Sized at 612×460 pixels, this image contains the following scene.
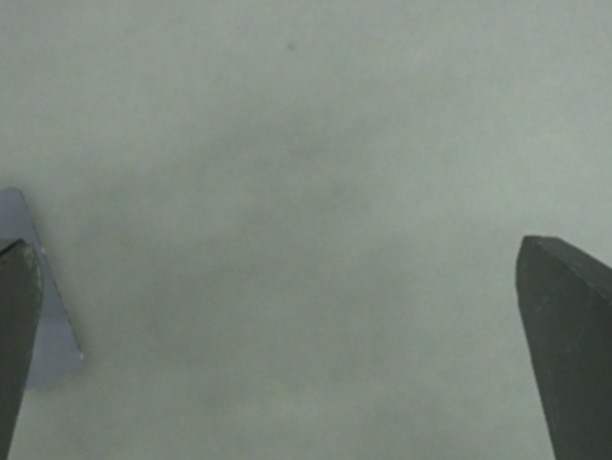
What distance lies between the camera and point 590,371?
12.3cm

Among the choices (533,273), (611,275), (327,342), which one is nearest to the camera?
(611,275)

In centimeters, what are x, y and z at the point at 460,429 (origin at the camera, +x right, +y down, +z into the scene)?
(4.1, 5.4, 23.5)

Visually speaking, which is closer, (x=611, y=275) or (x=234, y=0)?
(x=611, y=275)

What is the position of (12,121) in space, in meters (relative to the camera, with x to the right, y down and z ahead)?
(-0.082, -0.031, 0.240)

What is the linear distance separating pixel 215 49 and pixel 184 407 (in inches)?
3.89

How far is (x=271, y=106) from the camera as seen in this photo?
0.238 m

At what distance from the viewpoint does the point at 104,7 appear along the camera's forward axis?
240 mm

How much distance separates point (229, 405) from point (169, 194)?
6.0cm

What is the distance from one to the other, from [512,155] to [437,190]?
23 mm

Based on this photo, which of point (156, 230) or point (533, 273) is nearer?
point (533, 273)

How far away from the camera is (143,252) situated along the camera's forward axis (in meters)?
0.238

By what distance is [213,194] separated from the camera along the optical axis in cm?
23.8

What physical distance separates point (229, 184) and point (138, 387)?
0.200 feet

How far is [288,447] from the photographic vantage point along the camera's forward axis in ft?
0.775

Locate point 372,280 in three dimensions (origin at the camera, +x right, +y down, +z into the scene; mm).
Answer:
(18, 14, 236)

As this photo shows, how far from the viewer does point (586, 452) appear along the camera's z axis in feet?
0.415

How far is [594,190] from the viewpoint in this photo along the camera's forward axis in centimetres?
23.6

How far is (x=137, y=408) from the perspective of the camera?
23.7cm

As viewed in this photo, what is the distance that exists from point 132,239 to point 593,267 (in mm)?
141

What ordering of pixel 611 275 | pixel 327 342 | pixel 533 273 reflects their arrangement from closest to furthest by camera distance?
pixel 611 275 → pixel 533 273 → pixel 327 342
